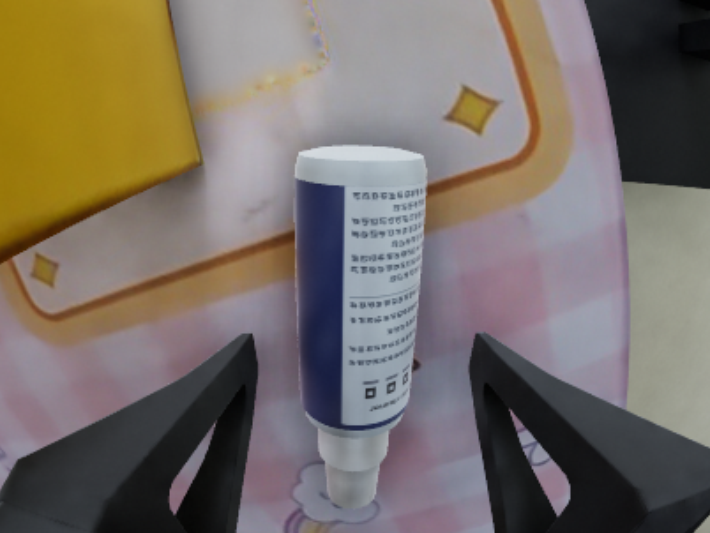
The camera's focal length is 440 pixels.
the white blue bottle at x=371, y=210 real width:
2.9 cm
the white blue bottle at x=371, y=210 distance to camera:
9.1 cm
